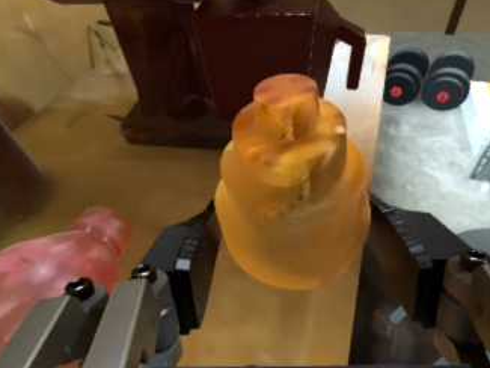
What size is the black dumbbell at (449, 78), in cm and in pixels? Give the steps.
True size ≈ 30.4 cm
Endpoints: (437, 109), (461, 51)
Size in the image = √((461 − 437)² + (109 − 51)²) = 63 px
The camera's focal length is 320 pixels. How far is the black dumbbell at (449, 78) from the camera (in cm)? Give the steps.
Distance = focal length × true size ÷ size in the image = 320 × 30.4 ÷ 63 = 154.4 cm
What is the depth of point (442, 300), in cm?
7.1
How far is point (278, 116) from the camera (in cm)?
8.4
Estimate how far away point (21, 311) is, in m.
0.143
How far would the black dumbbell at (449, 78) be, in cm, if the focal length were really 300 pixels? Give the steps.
Distance = focal length × true size ÷ size in the image = 300 × 30.4 ÷ 63 = 144.8 cm
